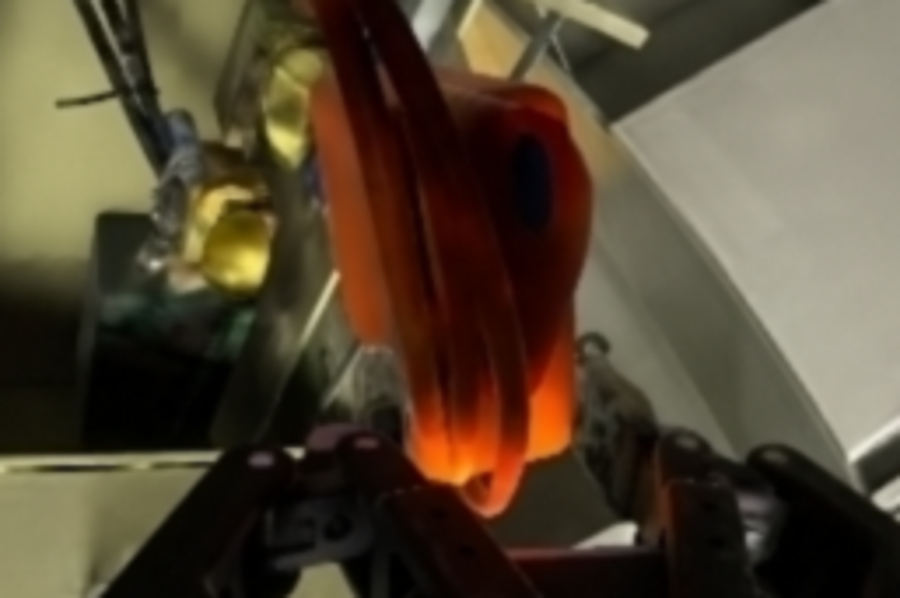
Query: What planar move lines the claw up with the small black tripod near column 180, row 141, no forward motion?
A. 13 cm to the left, 5 cm down
B. 13 cm to the right, 5 cm down
C. 13 cm to the left, 5 cm up
D. 13 cm to the right, 5 cm up
Result: C.
Query: How far forward, along the gripper's axis, is the small black tripod from the tips of the jaws?
A. 13 cm
B. 24 cm
Result: B.
